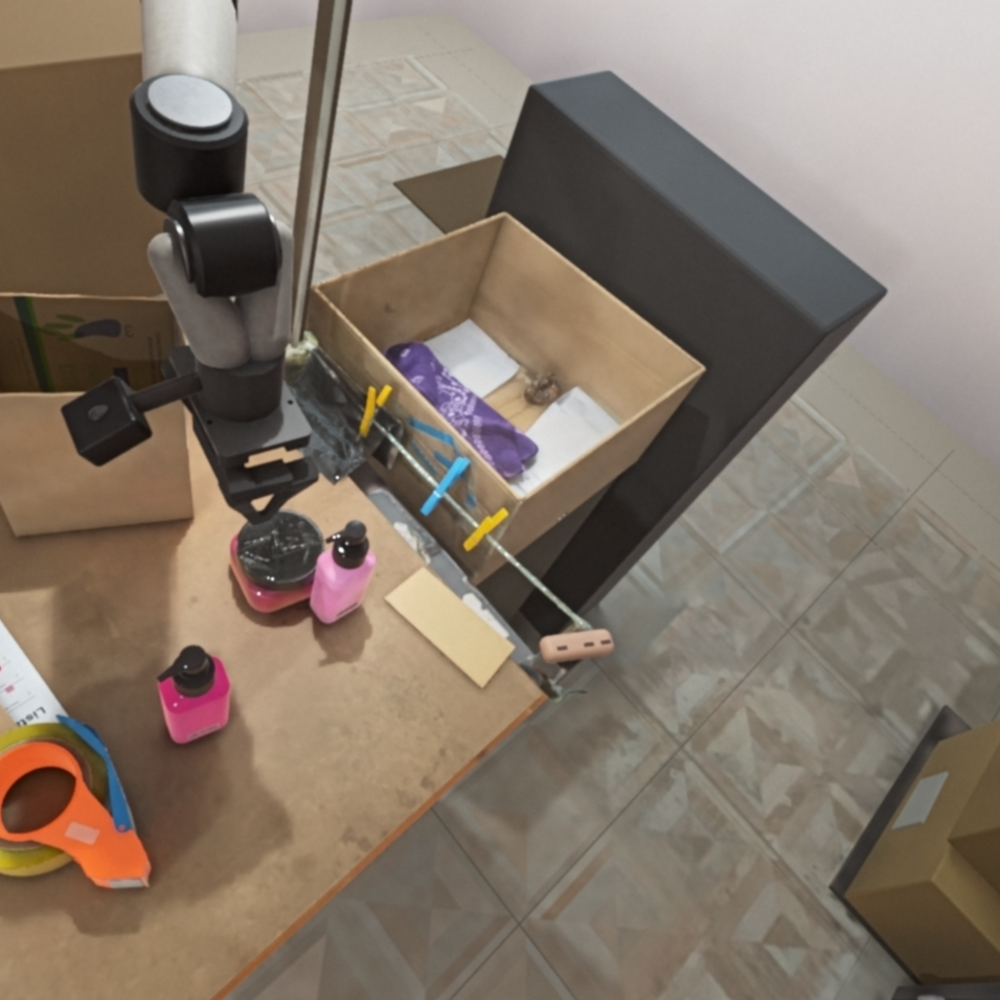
How big is the beige rectangular card at column 417, row 599 along its longest side?
0.148 m

